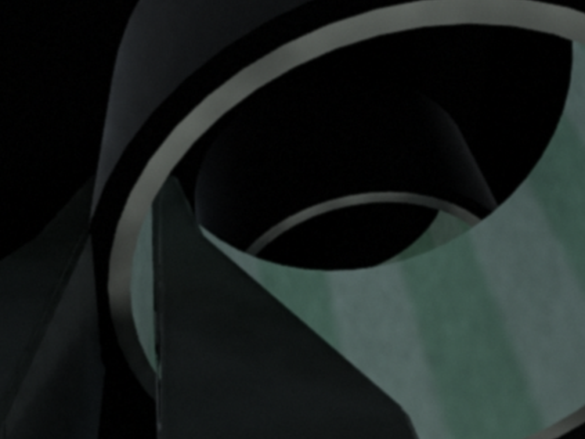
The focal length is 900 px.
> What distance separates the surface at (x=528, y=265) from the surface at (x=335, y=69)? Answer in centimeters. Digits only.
10.8
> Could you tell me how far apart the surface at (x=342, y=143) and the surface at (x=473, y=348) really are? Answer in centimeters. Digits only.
8.4
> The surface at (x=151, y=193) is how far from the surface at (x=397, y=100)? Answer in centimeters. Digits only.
15.0
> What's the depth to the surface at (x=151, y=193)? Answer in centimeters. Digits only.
11.3
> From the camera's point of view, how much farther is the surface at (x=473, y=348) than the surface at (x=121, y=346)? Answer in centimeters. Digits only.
3.4
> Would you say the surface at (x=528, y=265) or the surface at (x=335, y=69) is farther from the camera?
surface at (x=335, y=69)
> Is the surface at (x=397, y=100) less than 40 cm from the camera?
Yes.
